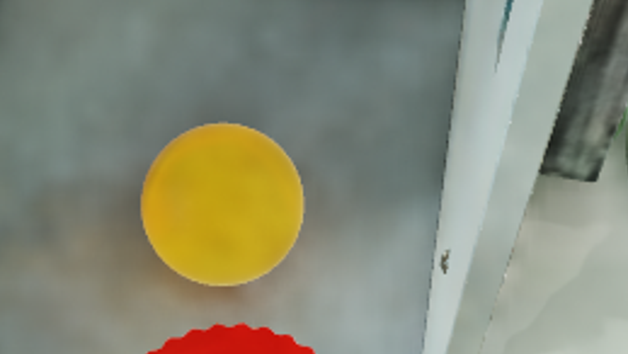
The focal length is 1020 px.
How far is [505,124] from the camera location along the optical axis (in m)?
0.20

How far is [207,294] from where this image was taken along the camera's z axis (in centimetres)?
40.7

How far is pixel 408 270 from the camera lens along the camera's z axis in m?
0.42

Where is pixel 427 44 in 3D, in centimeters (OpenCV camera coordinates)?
(5.5, -6.5, 50.2)

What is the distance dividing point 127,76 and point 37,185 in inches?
2.94

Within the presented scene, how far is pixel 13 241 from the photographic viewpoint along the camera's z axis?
42.0cm

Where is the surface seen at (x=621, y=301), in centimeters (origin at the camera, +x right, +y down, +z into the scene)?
(9.1, 3.7, 30.8)

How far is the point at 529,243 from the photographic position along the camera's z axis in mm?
320

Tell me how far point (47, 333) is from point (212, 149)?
0.328ft

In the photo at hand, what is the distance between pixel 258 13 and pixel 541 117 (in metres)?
0.33

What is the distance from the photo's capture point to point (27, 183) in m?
0.44

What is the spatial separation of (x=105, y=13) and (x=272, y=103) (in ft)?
0.35

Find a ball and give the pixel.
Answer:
(202, 221)

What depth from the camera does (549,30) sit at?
0.18 m

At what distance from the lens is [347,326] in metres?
0.40
